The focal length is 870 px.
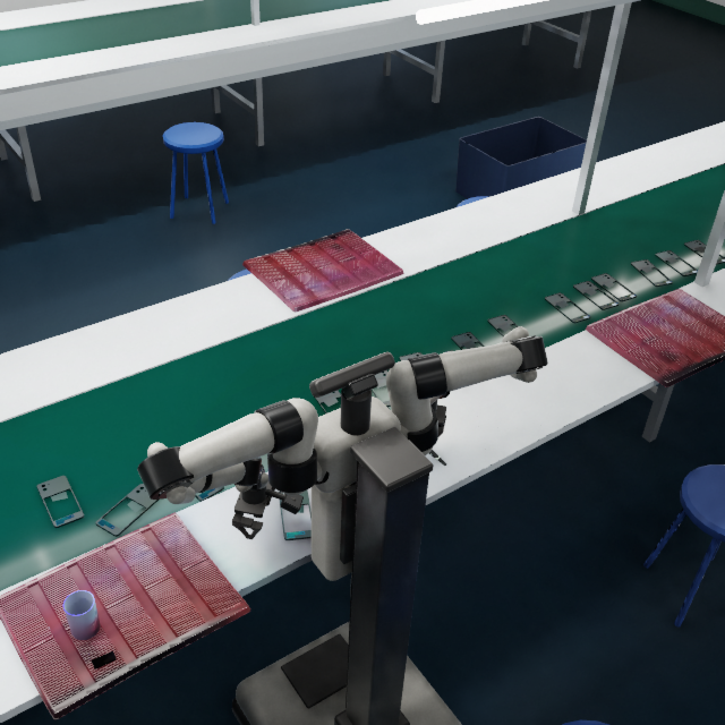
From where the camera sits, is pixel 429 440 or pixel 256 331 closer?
pixel 429 440

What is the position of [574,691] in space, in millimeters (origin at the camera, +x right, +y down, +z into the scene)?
(645, 999, 2632)

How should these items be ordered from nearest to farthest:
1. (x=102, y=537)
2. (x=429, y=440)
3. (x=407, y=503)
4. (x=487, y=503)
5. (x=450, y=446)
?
(x=407, y=503)
(x=429, y=440)
(x=102, y=537)
(x=450, y=446)
(x=487, y=503)

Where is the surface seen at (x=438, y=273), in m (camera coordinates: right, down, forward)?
(0.270, -0.314, 3.057)

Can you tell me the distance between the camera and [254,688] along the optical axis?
238.1 centimetres

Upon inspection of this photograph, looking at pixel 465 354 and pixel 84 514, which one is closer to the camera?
pixel 465 354

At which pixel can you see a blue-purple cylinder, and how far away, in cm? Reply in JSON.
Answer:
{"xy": [74, 605], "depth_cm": 184.5}

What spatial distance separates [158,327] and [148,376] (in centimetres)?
23.5

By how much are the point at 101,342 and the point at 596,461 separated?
1.930 meters

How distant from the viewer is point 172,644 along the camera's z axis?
1.842m

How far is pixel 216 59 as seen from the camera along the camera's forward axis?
1.508 m

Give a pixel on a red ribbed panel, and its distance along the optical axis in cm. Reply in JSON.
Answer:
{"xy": [307, 284], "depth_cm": 293.3}

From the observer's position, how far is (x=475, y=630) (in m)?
2.787

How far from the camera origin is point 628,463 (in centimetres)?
340.8

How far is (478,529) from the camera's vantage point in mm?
3116

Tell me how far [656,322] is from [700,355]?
192 millimetres

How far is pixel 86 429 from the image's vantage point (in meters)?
2.371

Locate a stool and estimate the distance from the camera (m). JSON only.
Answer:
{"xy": [702, 480], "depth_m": 2.712}

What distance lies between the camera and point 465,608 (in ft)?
9.349

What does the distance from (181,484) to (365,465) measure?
343mm
